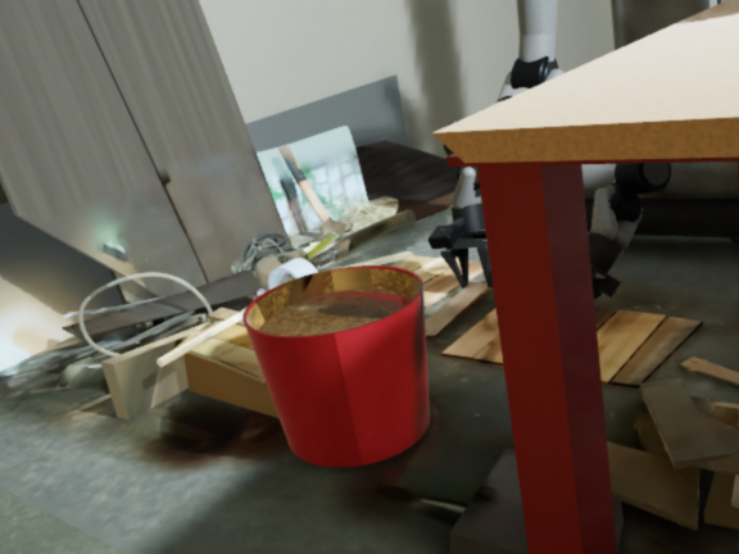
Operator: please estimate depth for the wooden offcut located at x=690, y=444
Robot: 80.1 cm
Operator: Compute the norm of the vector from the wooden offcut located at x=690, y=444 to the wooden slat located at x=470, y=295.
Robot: 61.4 cm
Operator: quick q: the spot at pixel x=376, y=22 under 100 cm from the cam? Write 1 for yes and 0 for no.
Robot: 0
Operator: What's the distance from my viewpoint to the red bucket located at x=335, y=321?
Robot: 102.9 cm
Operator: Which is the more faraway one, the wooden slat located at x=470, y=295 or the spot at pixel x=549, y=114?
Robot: the wooden slat located at x=470, y=295
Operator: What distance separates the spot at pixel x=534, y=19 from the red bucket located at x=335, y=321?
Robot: 80.7 cm
